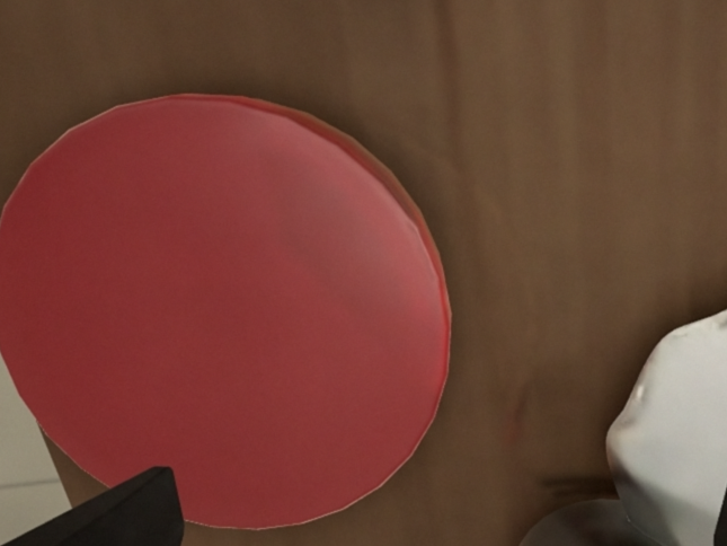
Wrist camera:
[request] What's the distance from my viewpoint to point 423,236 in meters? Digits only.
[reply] 0.155
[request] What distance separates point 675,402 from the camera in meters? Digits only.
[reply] 0.163
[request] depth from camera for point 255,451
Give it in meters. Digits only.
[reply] 0.175
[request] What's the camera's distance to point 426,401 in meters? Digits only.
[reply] 0.164
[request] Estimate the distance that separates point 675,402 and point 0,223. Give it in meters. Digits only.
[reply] 0.165
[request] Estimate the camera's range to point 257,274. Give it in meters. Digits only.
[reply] 0.161
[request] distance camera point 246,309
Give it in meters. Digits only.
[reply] 0.164
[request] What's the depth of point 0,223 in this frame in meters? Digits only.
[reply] 0.168
